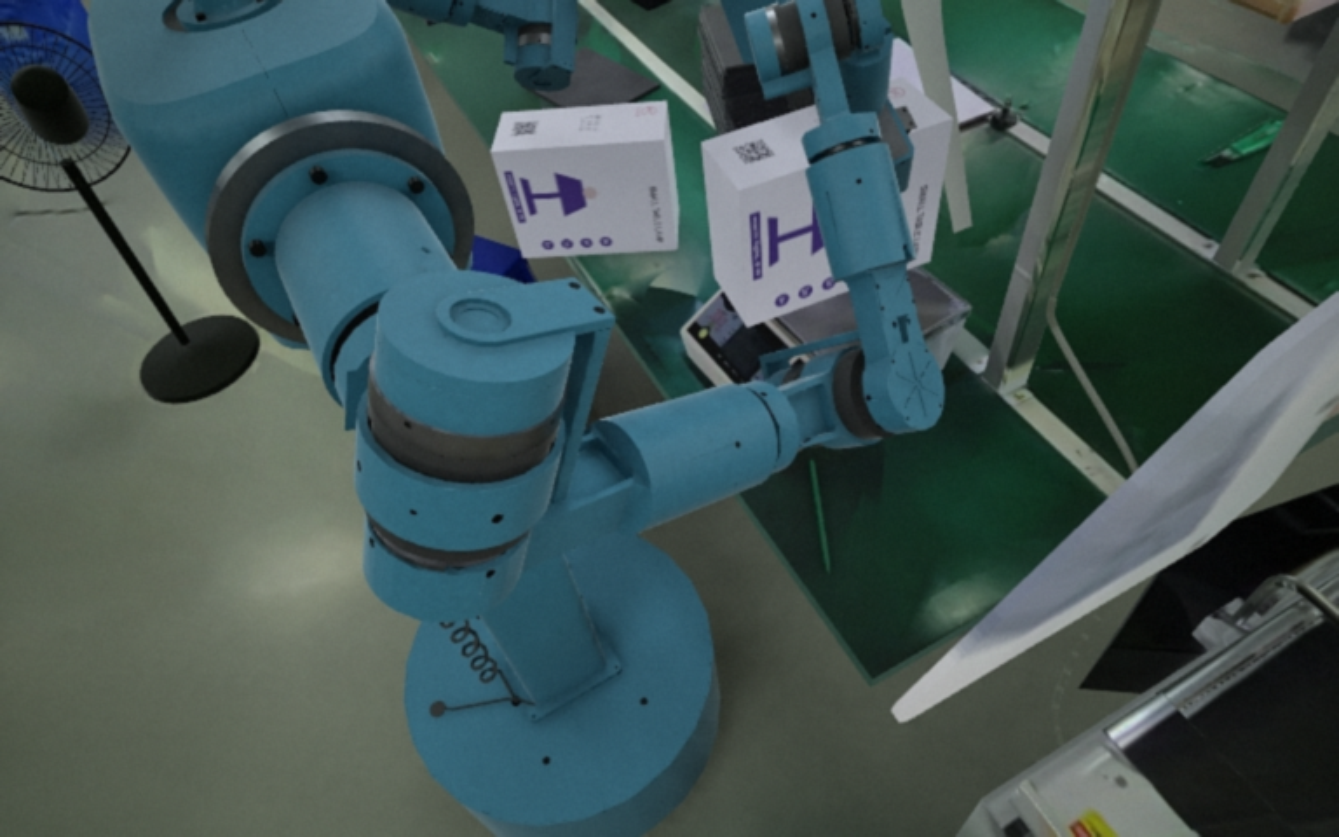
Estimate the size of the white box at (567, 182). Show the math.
Real span ≈ 27.9 cm
Edge pixels: (502, 187), (674, 174)
Span in the image = √((674 − 502)² + (187 − 174)²) = 172 px
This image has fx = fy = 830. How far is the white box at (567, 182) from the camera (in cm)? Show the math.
Distance from the camera = focal length × real span / span in the image = 830 × 27.9 / 172 = 134.6 cm
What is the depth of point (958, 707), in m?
1.631
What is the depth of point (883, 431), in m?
0.689
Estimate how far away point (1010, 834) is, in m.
0.867
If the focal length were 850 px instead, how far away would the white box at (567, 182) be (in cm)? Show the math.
Distance from the camera = focal length × real span / span in the image = 850 × 27.9 / 172 = 137.9 cm
